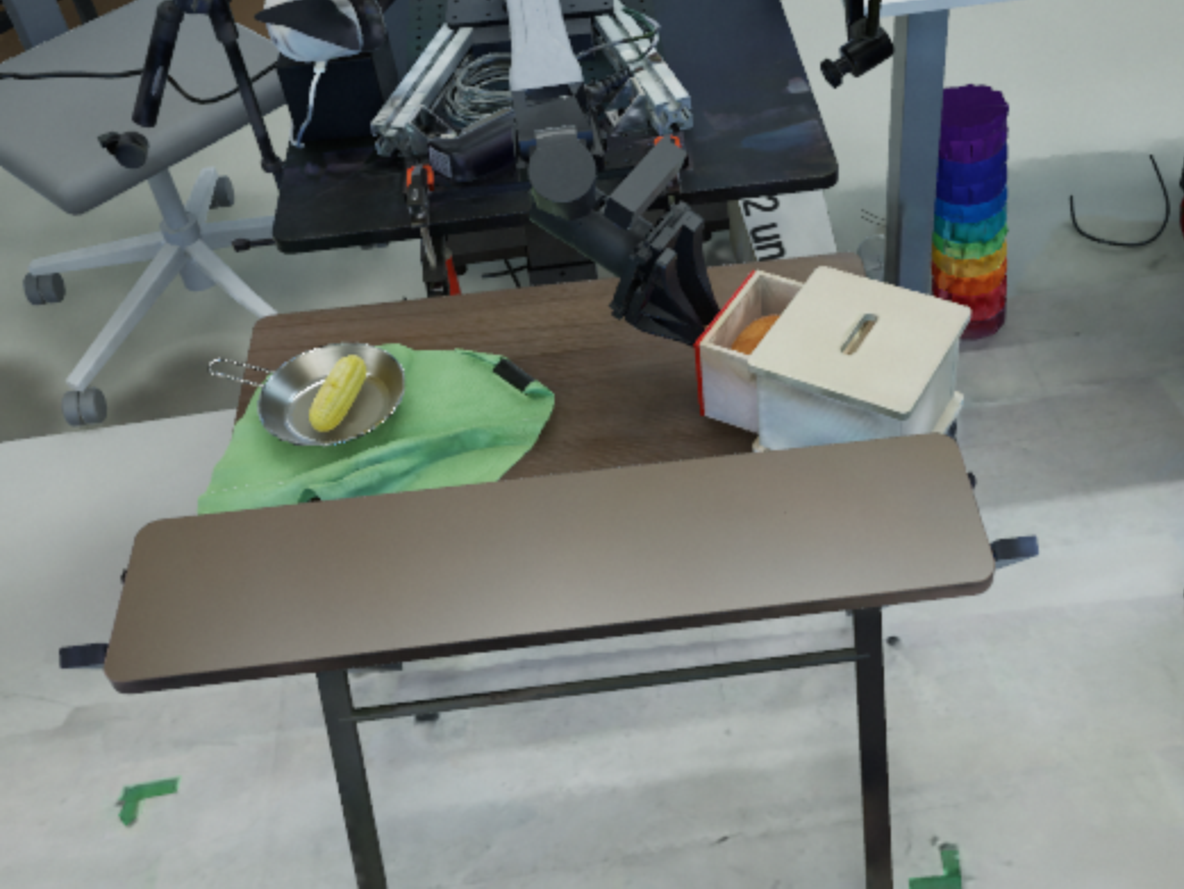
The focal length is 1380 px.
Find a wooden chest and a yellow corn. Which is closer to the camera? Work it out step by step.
Wooden chest: pixel (832, 378), depth ~ 115.3 cm
Yellow corn: pixel (332, 410), depth ~ 127.4 cm
Depths: 115.3 < 127.4
Answer: wooden chest
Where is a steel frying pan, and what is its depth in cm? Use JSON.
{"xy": [278, 394], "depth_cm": 131.4}
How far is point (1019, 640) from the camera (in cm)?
193.6
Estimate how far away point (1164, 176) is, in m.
2.670
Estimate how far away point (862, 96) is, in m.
2.926
